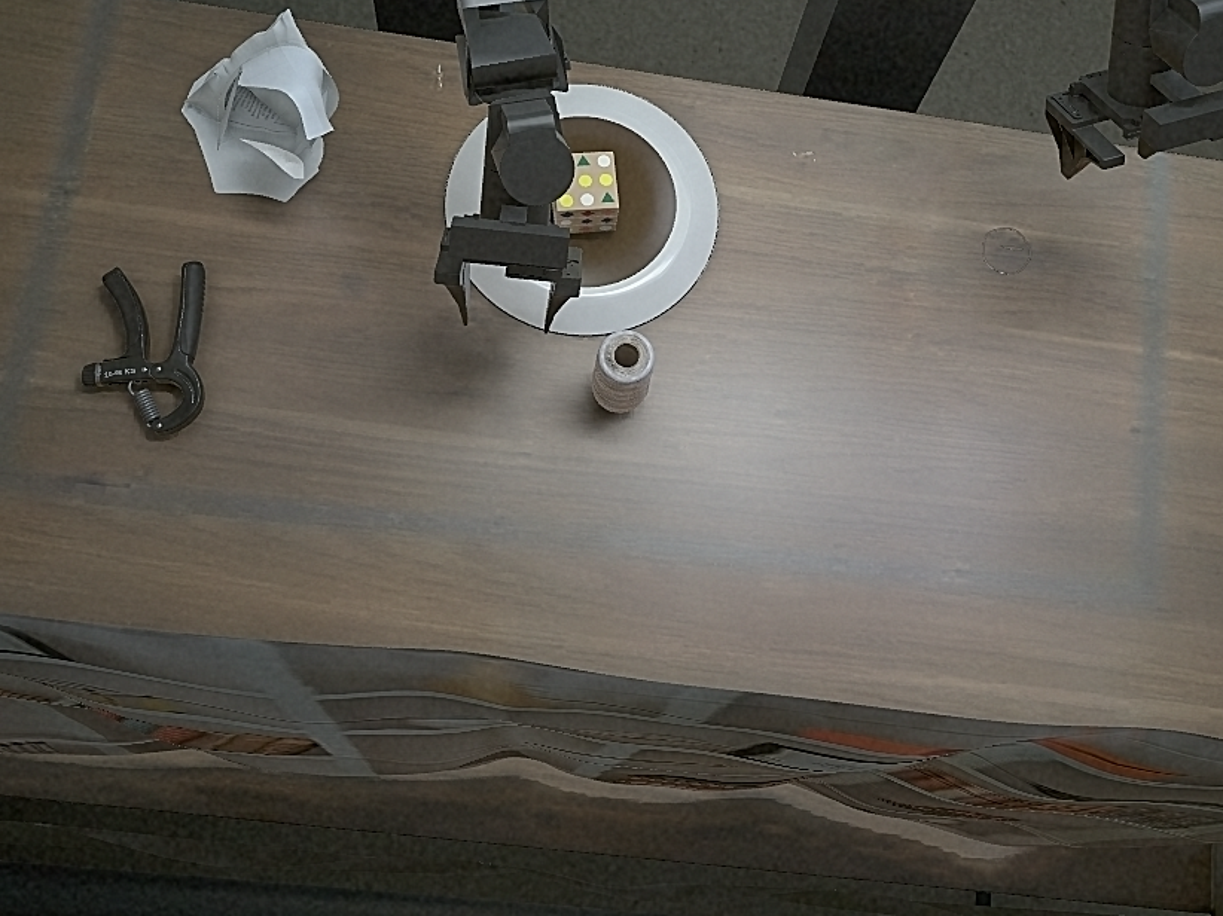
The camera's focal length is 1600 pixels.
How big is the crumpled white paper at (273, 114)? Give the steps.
True size: about 14.9 cm
Endpoints: (206, 166), (328, 73)
Size in pixels = sqrt((328 - 206)^2 + (166 - 73)^2) = 153 px
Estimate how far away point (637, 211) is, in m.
1.512
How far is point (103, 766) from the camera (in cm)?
130.9
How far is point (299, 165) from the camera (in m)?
1.422
